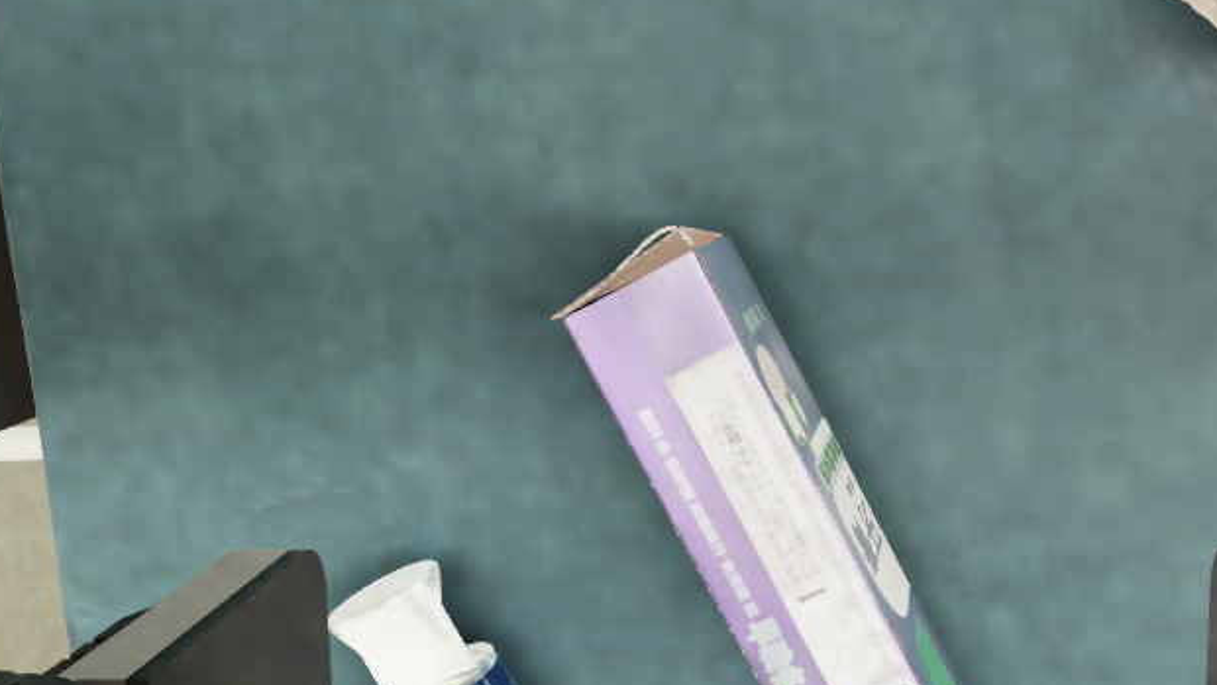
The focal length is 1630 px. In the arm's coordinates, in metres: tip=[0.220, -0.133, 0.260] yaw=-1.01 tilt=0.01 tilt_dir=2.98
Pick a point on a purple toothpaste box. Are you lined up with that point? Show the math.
Purple toothpaste box: at (684, 320)
Going straight down, the gripper lands at: (832, 279)
Gap right in the picture: about -0.034 m
Gap up in the picture: about -0.003 m
Picture right, in the arm's axes = (cos(yaw), sin(yaw)) = (cos(-1.01), sin(-1.01)) = (0.532, -0.847)
Picture up, in the arm's axes = (-sin(yaw), cos(yaw)) = (0.847, 0.532)
Move = gap right * picture right + gap up * picture up = -0.034 * (0.532, -0.847) + (-0.003) * (0.847, 0.532) = (-0.021, 0.027) m
Target = tip + move = (0.220, -0.133) + (-0.021, 0.027) = (0.199, -0.106) m
Distance to move = sqrt((-0.021)^2 + 0.027^2) = 0.034 m
Lined up (within 0.02 m)? 0.034 >= 0.02, so no
